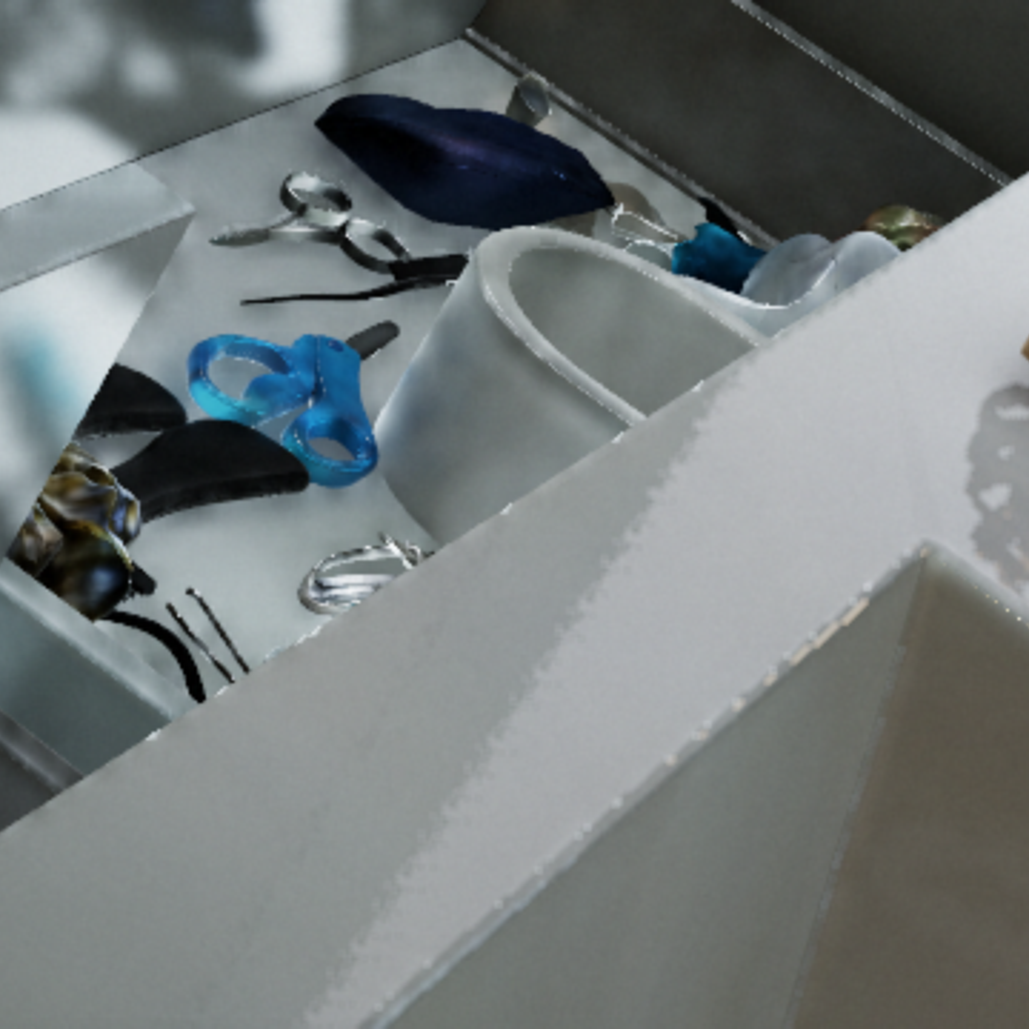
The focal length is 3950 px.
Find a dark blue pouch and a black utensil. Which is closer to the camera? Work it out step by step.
Dark blue pouch: at (421, 167), depth: about 136.8 cm
Black utensil: at (164, 481), depth: about 112.7 cm
Compare the depths: 112.7 < 136.8
Closer: black utensil
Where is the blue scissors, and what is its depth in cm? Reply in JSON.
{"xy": [290, 384], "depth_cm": 121.3}
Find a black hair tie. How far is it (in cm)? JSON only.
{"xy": [187, 673], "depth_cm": 105.9}
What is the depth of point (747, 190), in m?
1.532
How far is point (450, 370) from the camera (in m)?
1.194
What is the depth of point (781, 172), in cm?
152.8
